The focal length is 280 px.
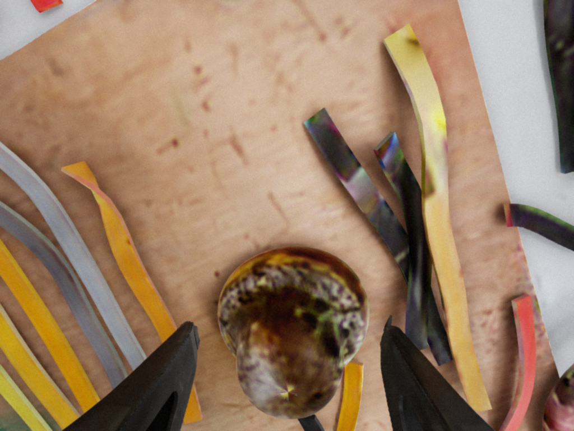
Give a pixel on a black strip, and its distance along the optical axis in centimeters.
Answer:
[380,221], 10.6 centimeters

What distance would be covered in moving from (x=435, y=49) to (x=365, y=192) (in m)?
0.05

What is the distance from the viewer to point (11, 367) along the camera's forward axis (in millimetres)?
140

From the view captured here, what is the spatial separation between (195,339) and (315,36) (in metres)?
0.11

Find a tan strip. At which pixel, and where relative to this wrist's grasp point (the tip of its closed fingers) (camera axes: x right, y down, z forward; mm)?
[454, 308], offset (65, -5, 12)

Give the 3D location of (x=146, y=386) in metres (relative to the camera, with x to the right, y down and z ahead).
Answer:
(-0.033, 0.040, 0.066)

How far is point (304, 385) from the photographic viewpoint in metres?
0.08

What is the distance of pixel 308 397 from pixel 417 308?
0.06 metres

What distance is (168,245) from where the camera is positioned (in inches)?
4.66

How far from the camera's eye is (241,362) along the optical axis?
0.281 feet

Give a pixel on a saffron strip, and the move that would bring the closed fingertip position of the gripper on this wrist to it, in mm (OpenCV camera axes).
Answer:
(53, 330), offset (-110, 12, 34)

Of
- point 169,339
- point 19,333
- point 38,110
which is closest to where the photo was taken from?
point 169,339

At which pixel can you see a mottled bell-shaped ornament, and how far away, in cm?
(297, 371), 8.1 cm

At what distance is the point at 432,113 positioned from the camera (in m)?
0.09

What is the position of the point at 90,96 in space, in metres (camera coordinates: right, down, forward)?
(-0.072, -0.044, 0.102)

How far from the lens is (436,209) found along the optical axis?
0.318ft

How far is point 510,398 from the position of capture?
0.14m

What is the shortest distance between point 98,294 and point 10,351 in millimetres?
54

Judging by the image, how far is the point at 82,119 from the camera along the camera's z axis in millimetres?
105

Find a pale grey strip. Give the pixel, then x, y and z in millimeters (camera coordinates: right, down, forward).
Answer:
(55, 218), at (-94, 1, 114)

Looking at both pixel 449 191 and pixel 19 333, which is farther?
pixel 19 333

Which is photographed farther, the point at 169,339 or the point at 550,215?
the point at 550,215

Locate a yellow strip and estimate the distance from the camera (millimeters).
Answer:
(58, 406), 141 millimeters
